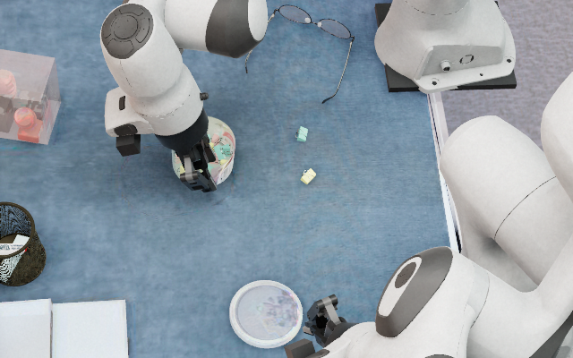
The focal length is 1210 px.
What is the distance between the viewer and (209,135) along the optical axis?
5.807ft

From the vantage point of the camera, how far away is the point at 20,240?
1.681 meters

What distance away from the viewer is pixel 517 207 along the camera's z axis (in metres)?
1.333

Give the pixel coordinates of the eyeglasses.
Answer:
(337, 30)

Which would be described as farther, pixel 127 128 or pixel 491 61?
pixel 491 61

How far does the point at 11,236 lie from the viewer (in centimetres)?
169.1

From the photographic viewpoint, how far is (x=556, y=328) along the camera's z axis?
1.203 meters

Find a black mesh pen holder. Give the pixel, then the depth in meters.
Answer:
(21,271), 1.623 meters

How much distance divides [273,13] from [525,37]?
3.892 ft

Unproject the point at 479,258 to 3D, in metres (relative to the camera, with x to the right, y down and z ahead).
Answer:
(0.230, 0.094, 1.438)

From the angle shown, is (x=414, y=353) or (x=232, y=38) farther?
(x=232, y=38)

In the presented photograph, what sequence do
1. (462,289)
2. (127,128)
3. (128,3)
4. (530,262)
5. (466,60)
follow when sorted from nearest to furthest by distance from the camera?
1. (462,289)
2. (530,262)
3. (128,3)
4. (127,128)
5. (466,60)

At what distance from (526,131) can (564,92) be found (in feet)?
5.557

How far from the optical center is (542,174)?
1.342 metres

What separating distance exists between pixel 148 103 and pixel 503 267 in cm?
48.4

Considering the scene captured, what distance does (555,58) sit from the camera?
2.912m

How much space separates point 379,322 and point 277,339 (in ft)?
1.439

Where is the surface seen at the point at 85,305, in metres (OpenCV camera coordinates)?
(-0.273, 0.172, 1.639)

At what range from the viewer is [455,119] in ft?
9.159
